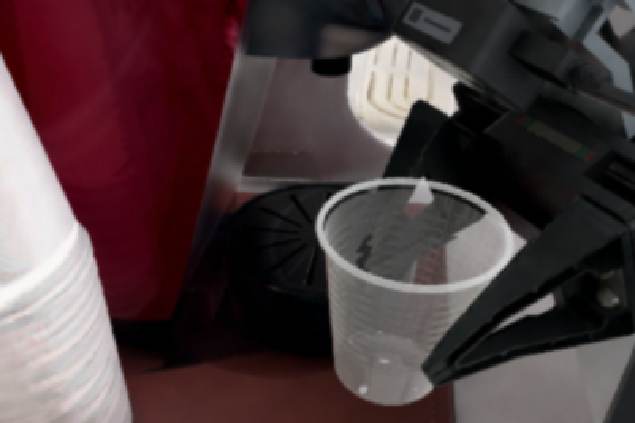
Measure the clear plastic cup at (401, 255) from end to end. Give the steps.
Actual size ≈ 8.7 cm
Edges: (335, 367), (445, 183)
Size in the image = √((445 - 335)² + (367 - 183)²) = 214 px
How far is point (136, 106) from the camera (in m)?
0.260
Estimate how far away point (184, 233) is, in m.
0.296
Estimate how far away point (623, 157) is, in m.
0.226
